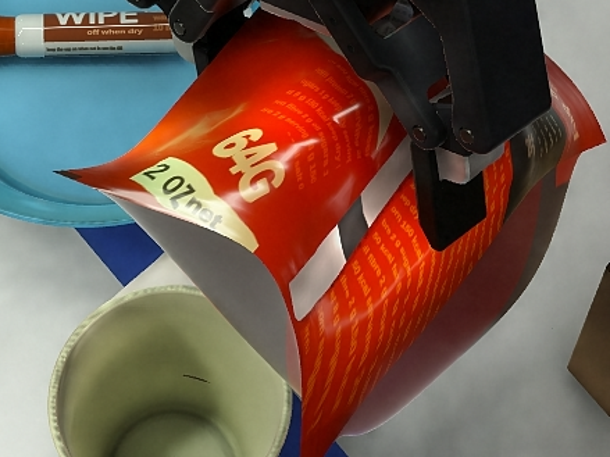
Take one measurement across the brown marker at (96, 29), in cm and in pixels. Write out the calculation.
True size ≈ 1.7 cm
Opposite edges: (96, 12), (97, 55)
Size in pixels = sqrt((97 - 96)^2 + (55 - 12)^2) = 43 px
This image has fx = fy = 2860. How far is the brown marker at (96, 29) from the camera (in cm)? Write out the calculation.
Distance = focal length * true size / size in pixels = 2860 * 1.7 / 43 = 113.1 cm
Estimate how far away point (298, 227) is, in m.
0.802
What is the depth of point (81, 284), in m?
1.090
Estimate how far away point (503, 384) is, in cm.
107.3
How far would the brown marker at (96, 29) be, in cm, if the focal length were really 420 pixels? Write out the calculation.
Distance = focal length * true size / size in pixels = 420 * 1.7 / 43 = 16.6 cm
